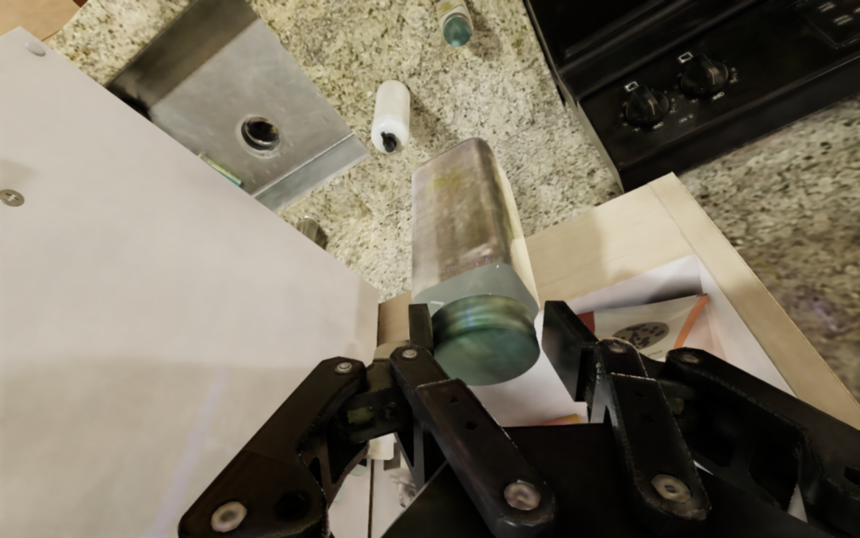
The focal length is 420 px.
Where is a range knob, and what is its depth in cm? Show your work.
Position in the image: (697, 83)
Edges: (686, 69), (721, 86)
Apparent size = √((721 − 686)² + (86 − 69)²) = 39 px
Actual size ≈ 5.0 cm
Distance from the camera = focal length × actual size ÷ apparent size = 420 × 5.0 ÷ 39 = 53.8 cm
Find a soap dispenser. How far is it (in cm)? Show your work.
Position in the image: (390, 111)
Edges: (373, 116), (409, 117)
Apparent size = √((409 − 373)² + (117 − 116)²) = 36 px
Actual size ≈ 6.1 cm
Distance from the camera = focal length × actual size ÷ apparent size = 420 × 6.1 ÷ 36 = 71.2 cm
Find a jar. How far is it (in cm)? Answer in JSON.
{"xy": [476, 256], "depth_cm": 16.4}
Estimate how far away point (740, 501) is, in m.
0.076
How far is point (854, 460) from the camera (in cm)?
8.1
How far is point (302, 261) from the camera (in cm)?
28.6
